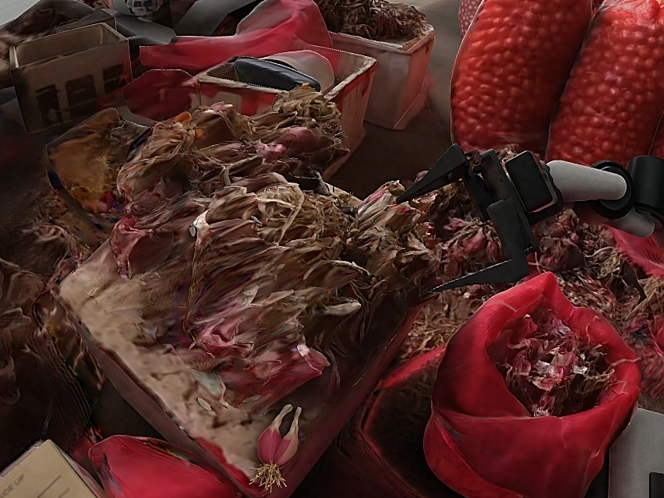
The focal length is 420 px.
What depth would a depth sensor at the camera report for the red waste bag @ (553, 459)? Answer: Looks like 424 mm.
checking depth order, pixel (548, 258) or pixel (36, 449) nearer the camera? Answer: Pixel (36, 449).
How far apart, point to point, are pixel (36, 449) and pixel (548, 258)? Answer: Around 1166 mm, point to point.
